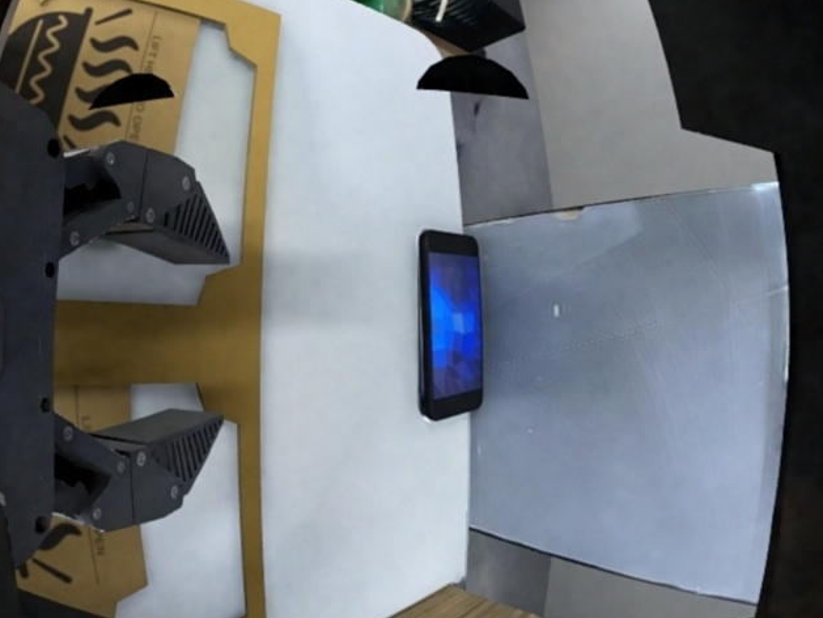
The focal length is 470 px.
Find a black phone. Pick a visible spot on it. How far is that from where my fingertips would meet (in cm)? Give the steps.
Where the fingertips would meet: at (203, 338), depth: about 20.8 cm
Black phone: at (438, 262), depth: about 41.1 cm
Forward = object depth - fingertip depth = 41.1 - 20.8 = 20.3 cm
Right of the fingertips: about 14.5 cm
Down from the fingertips: about -6.4 cm
Total distance = sqrt(forward^2 + right^2 + down^2) = sqrt(20.3^2 + 14.5^2 + (-6.4)^2) = 25.8 cm
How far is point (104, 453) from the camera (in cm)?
11.0
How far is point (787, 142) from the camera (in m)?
0.012
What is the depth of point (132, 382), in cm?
25.0
